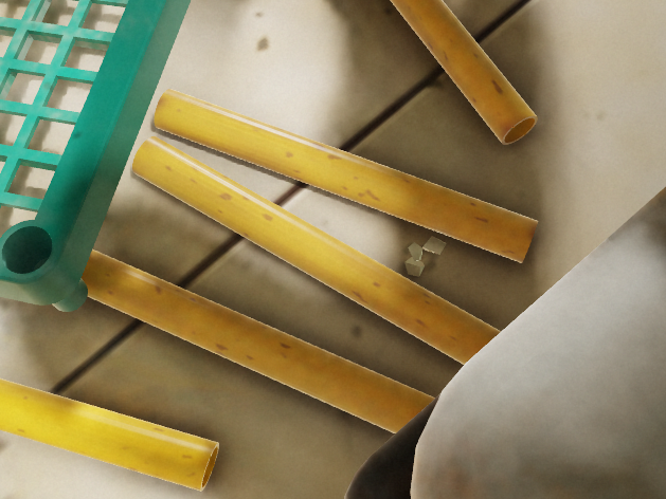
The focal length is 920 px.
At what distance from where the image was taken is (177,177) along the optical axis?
15.83 inches

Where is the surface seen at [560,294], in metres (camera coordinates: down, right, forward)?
(0.010, 0.051, 0.208)

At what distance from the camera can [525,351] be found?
0.643ft

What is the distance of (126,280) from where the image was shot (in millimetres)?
382

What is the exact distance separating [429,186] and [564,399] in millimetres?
225

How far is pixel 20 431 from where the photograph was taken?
36.0 cm

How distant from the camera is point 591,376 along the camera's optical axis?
0.602 feet

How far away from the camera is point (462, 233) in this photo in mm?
396

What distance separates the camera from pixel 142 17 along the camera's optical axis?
379mm

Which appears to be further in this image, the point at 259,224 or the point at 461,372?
the point at 259,224

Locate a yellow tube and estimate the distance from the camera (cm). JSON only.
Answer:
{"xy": [345, 391], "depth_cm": 36.4}

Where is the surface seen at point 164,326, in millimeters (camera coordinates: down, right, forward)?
(32, -70, 380)

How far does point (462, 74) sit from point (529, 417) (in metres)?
0.271

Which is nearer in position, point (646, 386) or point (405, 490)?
point (646, 386)

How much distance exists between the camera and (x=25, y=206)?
346 millimetres

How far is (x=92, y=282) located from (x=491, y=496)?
0.244 m

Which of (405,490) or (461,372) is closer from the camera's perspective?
(461,372)

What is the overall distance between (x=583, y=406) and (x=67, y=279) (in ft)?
0.734
